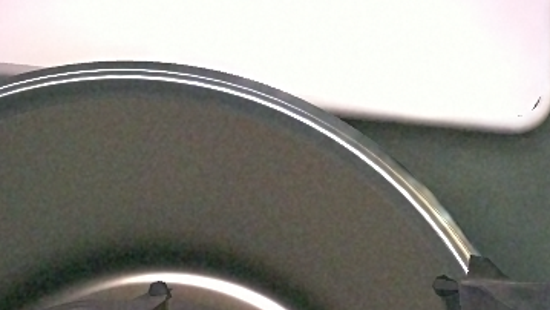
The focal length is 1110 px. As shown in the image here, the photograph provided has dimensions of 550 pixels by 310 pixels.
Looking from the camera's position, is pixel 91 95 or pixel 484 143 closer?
pixel 91 95

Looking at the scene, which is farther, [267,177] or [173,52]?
[173,52]

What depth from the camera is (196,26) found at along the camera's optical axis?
226 mm

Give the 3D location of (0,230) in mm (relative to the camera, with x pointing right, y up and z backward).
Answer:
(-49, -14, -200)

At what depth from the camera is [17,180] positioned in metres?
0.191

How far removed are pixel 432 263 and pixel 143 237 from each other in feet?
0.213

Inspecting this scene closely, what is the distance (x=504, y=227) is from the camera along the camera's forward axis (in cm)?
21.4

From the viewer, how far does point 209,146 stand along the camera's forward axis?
186mm

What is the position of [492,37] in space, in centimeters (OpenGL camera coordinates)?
(4.4, 2.4, -22.3)

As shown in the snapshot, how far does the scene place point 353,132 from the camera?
0.165 m

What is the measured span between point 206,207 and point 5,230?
0.036 metres

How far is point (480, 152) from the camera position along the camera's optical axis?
0.220m

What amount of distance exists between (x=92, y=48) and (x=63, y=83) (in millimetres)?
56

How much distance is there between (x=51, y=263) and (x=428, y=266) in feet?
0.250

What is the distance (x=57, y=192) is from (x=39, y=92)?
0.106 feet

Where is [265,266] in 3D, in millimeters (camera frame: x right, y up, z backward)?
(-2, -21, -207)

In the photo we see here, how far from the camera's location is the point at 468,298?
8.9 cm

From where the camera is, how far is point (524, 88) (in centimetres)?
21.9

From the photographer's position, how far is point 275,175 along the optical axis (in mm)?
187

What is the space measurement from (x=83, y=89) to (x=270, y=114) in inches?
1.15
